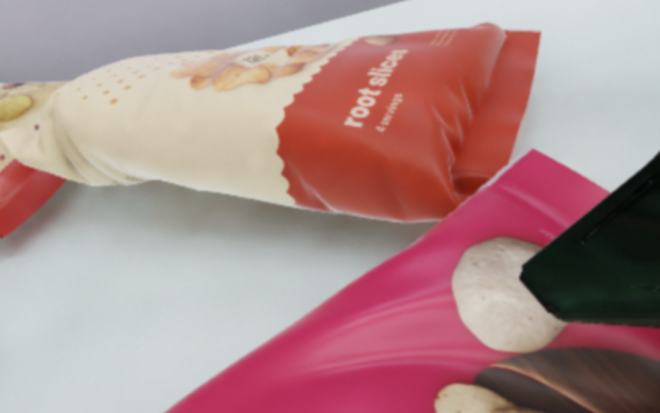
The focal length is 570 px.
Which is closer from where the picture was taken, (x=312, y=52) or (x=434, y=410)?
(x=434, y=410)

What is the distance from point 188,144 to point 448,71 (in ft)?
0.40

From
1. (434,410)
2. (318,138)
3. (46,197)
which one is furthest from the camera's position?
(46,197)

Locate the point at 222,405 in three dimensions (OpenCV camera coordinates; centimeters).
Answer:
(-2.5, 4.6, 12.7)

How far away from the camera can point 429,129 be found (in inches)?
9.20

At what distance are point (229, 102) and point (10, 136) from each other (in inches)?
5.67

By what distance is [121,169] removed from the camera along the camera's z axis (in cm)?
31.2

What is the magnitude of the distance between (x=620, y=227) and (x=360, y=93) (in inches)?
6.62

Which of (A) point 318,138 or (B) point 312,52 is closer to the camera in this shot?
(A) point 318,138

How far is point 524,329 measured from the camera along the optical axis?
132 mm

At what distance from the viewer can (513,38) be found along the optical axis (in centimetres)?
34.0

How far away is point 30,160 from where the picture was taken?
308mm

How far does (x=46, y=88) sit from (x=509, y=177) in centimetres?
36.4

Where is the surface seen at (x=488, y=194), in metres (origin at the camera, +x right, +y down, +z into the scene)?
(0.046, -0.003, 0.172)

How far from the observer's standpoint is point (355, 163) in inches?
9.09

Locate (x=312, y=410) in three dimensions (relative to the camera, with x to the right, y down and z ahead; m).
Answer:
(-0.004, 0.044, 0.120)

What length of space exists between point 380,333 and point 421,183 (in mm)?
97

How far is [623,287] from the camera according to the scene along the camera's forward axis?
8.9 cm

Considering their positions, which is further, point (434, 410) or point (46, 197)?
point (46, 197)

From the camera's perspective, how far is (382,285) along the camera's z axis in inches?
5.72

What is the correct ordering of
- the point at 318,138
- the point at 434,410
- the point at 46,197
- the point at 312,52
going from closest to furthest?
the point at 434,410
the point at 318,138
the point at 312,52
the point at 46,197

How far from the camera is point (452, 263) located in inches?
5.76

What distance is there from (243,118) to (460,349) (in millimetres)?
156
